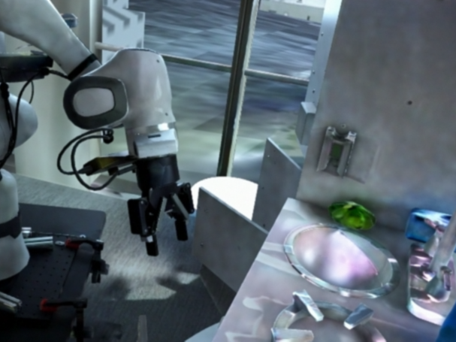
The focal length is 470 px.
Give me a length estimate for the green toy vegetable at x=348, y=209. Give it in inches. A rough figure will do.
Answer: 3
Tell me if the green toy vegetable at x=348, y=209 would slide into a 4 inches opening without touching the sides. Reply YES or NO.
Answer: YES
From the camera, how far is the green toy vegetable at x=348, y=209, in inches? A rough figure will do.
Answer: 29
